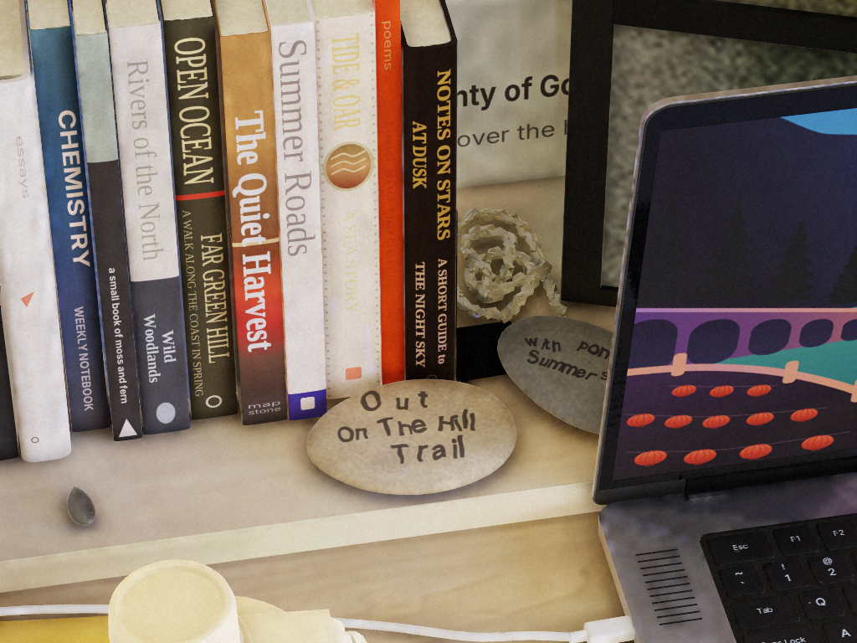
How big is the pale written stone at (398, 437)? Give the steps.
Physical size ≈ 8.9 cm
Endpoints: (307, 437), (516, 437)
Size in pixels = 516 - 307 = 209 px
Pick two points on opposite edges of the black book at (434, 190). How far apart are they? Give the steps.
Physical size ≈ 2.3 cm
Endpoints: (402, 190), (456, 190)
Size in pixels = 456 - 402 = 54 px
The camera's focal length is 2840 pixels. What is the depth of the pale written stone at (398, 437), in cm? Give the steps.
Depth = focal length · physical size / size in pixels = 2840 · 8.9 / 209 = 120.9 cm
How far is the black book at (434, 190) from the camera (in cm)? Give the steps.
Depth = focal length · physical size / size in pixels = 2840 · 2.3 / 54 = 121.0 cm
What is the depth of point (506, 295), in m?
1.304
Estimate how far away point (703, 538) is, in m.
1.189
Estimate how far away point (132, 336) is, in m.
1.193
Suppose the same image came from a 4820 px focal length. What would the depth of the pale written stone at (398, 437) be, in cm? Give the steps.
Depth = focal length · physical size / size in pixels = 4820 · 8.9 / 209 = 205.3 cm
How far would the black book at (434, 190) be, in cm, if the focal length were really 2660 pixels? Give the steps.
Depth = focal length · physical size / size in pixels = 2660 · 2.3 / 54 = 113.3 cm
